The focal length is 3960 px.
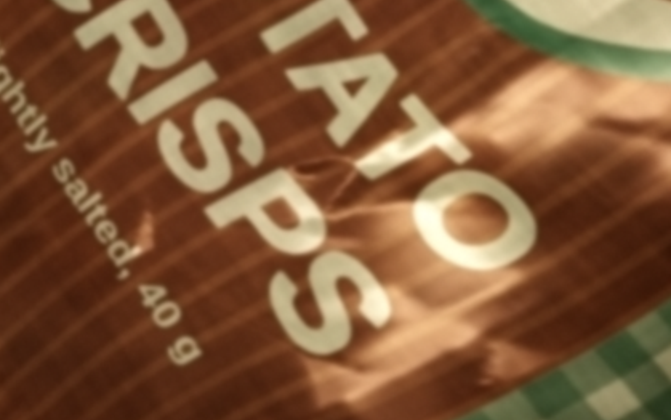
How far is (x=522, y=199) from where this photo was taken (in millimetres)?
582

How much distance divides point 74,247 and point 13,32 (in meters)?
0.044

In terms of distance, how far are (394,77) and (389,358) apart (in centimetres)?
4.6

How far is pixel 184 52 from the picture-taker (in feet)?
1.999

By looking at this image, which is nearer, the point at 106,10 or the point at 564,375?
the point at 564,375

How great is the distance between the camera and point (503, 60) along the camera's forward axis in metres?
0.591

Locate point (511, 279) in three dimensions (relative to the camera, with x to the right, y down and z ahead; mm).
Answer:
(26, 10, 579)

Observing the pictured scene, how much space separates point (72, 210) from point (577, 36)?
8.2 cm

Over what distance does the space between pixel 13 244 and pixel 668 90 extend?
10.4 centimetres

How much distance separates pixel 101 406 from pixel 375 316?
45 mm

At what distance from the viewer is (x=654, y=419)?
58.2 centimetres

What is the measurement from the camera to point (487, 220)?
58.2cm

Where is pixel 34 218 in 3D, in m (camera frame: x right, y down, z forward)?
(-0.046, 0.001, 0.610)

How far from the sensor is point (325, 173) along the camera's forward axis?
1.930 feet

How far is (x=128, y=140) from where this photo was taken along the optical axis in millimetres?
606

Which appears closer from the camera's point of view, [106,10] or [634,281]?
[634,281]

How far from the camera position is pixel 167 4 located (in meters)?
0.616

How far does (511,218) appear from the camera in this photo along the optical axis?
58.2cm

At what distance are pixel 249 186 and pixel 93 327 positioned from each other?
32 mm

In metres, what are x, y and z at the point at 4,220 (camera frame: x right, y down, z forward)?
(-0.051, 0.002, 0.614)
